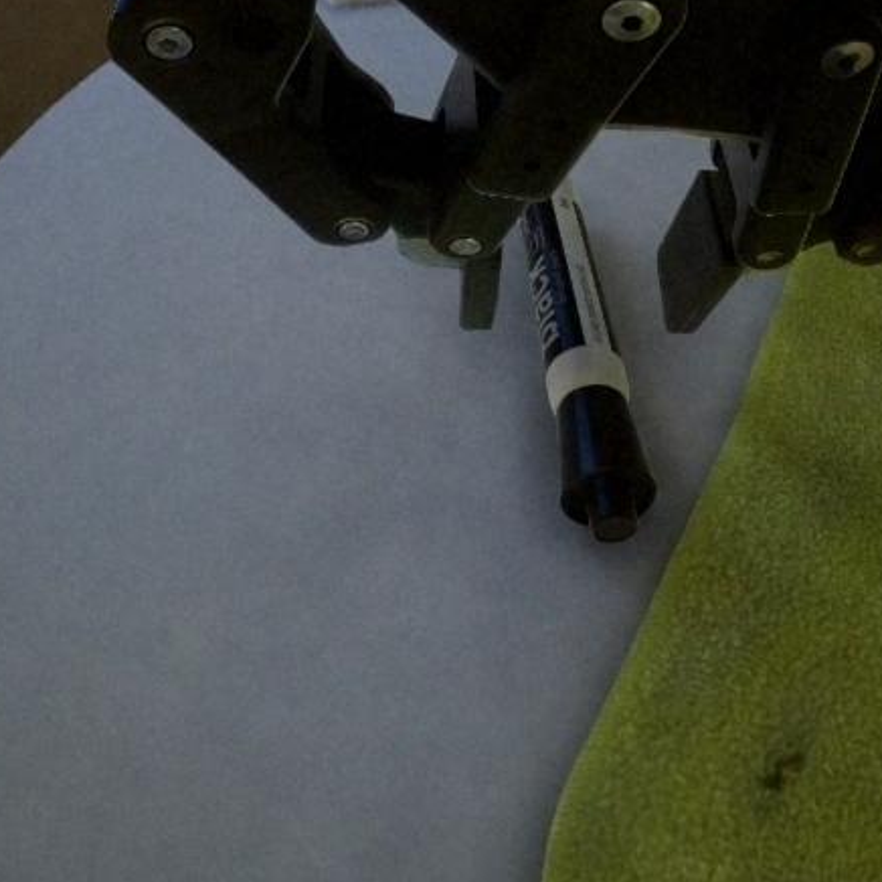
How far to go forward till I'm level with the dry erase marker @ x=549, y=247, in millimeters? Format: JSON
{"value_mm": 7}
How far to go forward till I'm level with the surface at x=389, y=385, in millimeters? Format: JSON
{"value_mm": 7}
To aim at the dry erase marker @ x=549, y=247, where should the TCP go, across and up or down, in millimeters? Format: JSON Use signs: + is left and up.
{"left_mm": 5, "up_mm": 17}
Quick one: lateral offset from the jaws to the surface at x=268, y=387, in millimeters? Format: JSON Positive means left.
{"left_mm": 71}
The surface at x=389, y=385 is on the left or the right of the end effector? Format: JSON
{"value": "left"}
how far forward along the gripper's pointing direction is the surface at x=268, y=387 relative to the finger tips
I need it in millimeters. Format: JSON
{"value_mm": 7}
In the wrist camera image, what side-to-side and up-down translation aligns the tool tip with the surface at x=816, y=338, in millimeters? Format: JSON Count left and up as positive.
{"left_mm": -68, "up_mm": -2}
